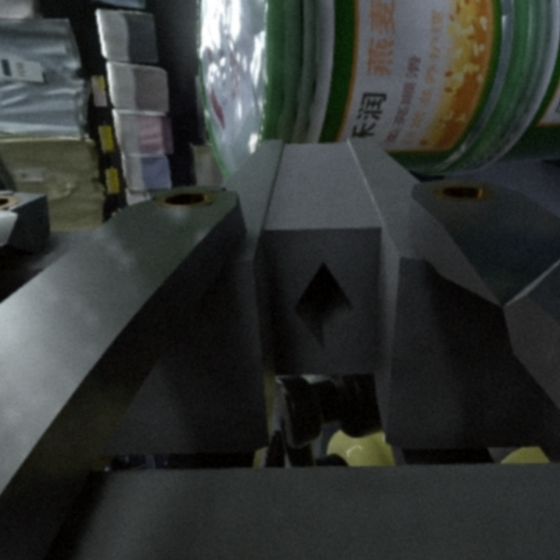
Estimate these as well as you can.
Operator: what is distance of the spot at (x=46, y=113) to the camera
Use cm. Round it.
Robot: 153 centimeters
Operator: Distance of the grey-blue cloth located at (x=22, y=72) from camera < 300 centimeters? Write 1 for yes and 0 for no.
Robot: 1
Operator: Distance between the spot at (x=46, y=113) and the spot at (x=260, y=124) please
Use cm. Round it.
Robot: 161 centimeters
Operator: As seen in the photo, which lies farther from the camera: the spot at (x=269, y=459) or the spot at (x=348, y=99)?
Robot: The spot at (x=269, y=459)
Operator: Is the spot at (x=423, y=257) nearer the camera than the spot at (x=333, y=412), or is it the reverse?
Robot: The spot at (x=423, y=257)
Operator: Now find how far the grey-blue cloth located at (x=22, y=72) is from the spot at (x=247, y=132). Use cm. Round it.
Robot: 156 centimeters
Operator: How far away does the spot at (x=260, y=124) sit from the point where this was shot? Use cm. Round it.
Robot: 16 centimeters
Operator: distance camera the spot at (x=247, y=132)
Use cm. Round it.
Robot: 17 centimeters
